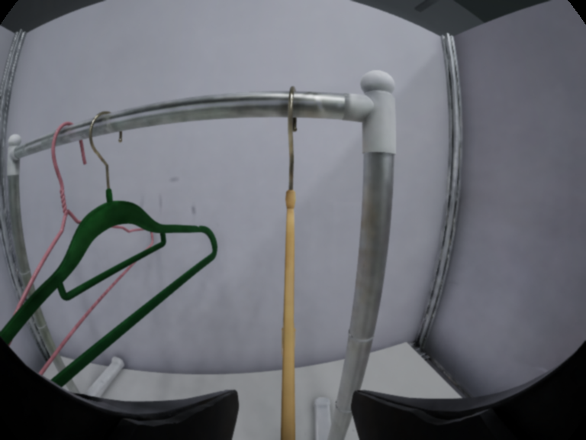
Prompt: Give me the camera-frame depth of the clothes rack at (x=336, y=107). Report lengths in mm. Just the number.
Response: 146

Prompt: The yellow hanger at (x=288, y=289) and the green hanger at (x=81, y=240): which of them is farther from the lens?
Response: green hanger

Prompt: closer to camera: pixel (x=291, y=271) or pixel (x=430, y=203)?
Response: pixel (x=291, y=271)

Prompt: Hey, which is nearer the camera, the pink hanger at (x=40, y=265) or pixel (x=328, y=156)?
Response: pink hanger at (x=40, y=265)

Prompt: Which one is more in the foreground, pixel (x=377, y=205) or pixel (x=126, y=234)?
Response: pixel (x=377, y=205)

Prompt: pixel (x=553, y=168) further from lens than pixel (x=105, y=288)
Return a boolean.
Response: false

